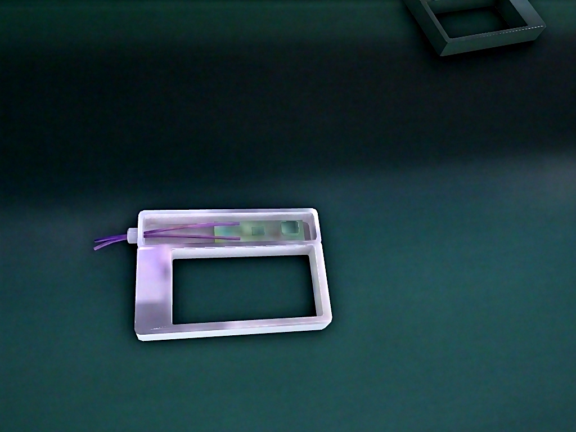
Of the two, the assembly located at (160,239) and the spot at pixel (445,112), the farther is the spot at pixel (445,112).
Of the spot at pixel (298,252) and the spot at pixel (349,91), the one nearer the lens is the spot at pixel (298,252).
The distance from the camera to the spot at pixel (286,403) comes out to 21.3 centimeters.
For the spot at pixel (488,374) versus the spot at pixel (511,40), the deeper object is the spot at pixel (511,40).
